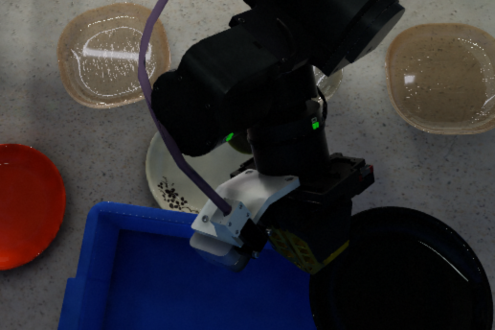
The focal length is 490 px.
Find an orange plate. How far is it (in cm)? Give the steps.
Pixel: (20, 210)
Edges: (3, 143), (3, 270)
Apparent size = 270 - 143 = 127 px
True size ~ 15.1 cm
Distance from the camera = focal length * true size / apparent size = 490 * 15.1 / 127 = 58.3 cm
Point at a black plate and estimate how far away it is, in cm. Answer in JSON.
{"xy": [392, 320], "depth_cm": 41.4}
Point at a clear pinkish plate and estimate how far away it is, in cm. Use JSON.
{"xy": [444, 91], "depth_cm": 58.6}
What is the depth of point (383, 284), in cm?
42.2
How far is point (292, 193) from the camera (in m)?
0.350
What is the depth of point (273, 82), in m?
0.334
